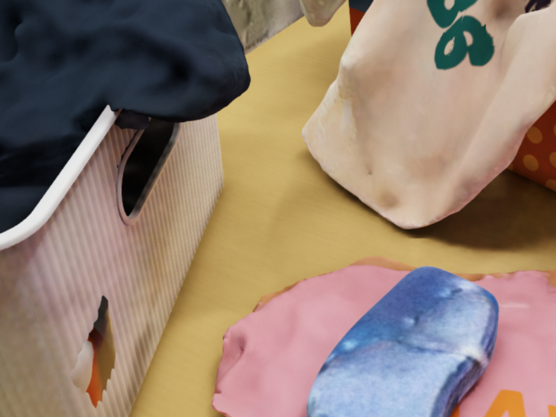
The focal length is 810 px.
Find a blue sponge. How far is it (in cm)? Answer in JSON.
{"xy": [436, 321], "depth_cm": 42.7}
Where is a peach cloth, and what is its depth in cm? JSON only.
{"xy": [418, 166], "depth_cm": 53.2}
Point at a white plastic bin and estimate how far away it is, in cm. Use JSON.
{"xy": [15, 358], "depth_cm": 34.2}
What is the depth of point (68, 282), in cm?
34.6
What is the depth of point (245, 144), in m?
0.649
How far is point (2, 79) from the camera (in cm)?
39.0
